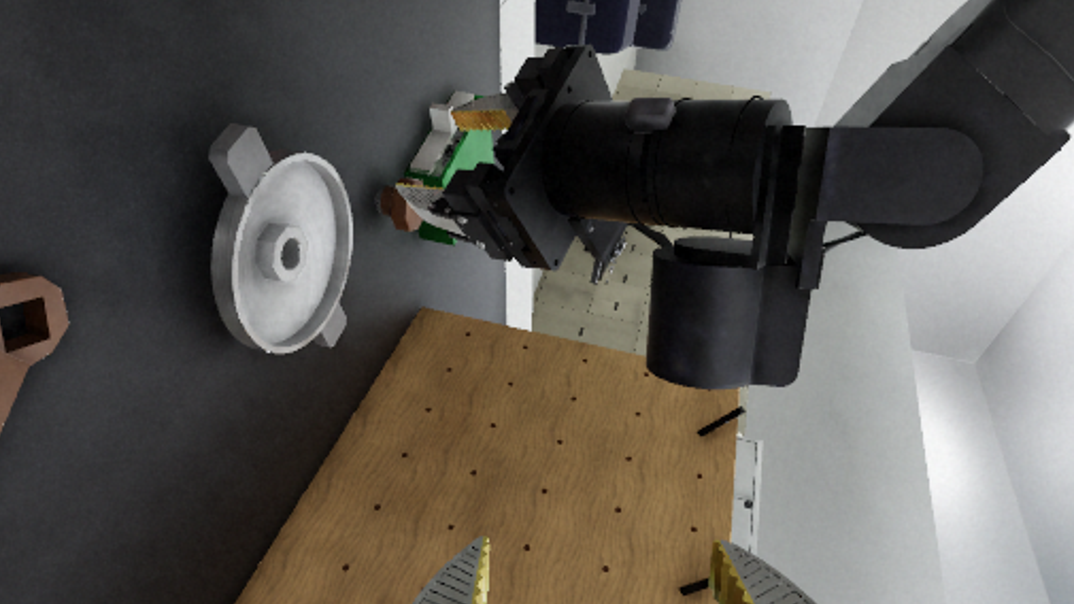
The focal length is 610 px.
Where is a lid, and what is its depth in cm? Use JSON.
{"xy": [258, 271], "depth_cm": 34.8}
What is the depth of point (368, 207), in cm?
48.2
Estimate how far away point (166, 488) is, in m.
0.33
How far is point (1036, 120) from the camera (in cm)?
22.1
